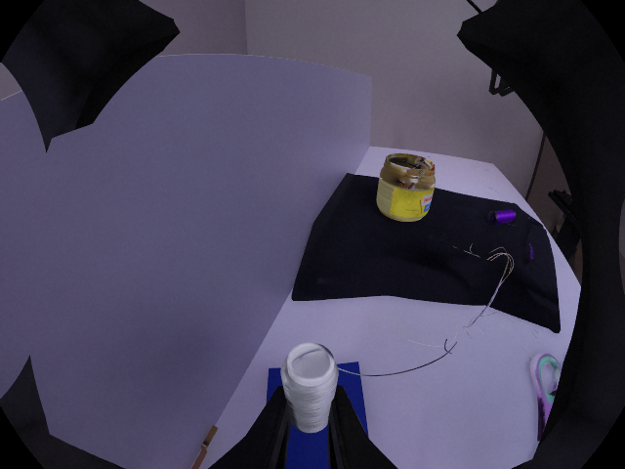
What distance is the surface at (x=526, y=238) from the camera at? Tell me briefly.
Roughly 26.3 cm.
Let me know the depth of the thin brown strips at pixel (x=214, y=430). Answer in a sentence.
It's 11.3 cm away.
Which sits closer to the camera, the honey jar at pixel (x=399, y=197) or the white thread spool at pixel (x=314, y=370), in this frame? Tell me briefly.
The white thread spool, it seems.
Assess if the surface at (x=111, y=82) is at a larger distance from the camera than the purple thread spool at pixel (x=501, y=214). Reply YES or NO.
NO
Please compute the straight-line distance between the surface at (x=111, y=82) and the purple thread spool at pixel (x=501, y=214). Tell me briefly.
Best guess: 39.7 cm.
